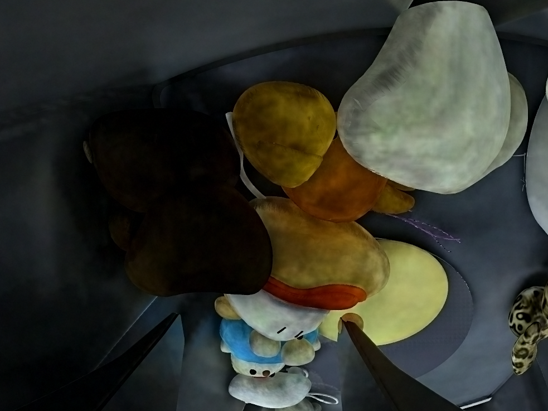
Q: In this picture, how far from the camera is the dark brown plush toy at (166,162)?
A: Approximately 5.4 centimetres.
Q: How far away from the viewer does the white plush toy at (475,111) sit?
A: Approximately 3.2 centimetres.
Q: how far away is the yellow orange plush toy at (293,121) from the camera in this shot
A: Approximately 4.2 centimetres.
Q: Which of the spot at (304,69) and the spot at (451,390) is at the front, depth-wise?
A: The spot at (304,69).
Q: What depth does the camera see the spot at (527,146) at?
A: Approximately 6.1 centimetres.
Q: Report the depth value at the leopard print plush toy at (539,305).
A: Approximately 6.7 centimetres.
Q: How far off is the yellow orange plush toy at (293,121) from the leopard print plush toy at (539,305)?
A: Approximately 13.9 centimetres.
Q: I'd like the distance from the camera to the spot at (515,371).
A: Approximately 6.9 centimetres.
